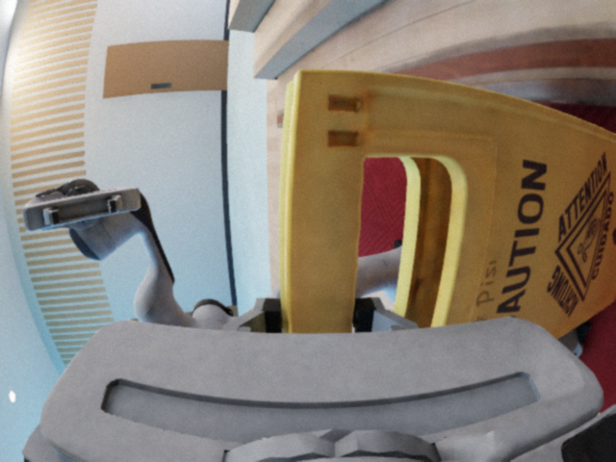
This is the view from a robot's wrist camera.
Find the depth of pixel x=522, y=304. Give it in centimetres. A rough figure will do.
19
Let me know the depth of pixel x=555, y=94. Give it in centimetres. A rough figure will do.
36
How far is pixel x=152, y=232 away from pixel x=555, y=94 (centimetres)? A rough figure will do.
89
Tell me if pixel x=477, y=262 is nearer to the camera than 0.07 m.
No.
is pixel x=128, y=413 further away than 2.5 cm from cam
Yes.
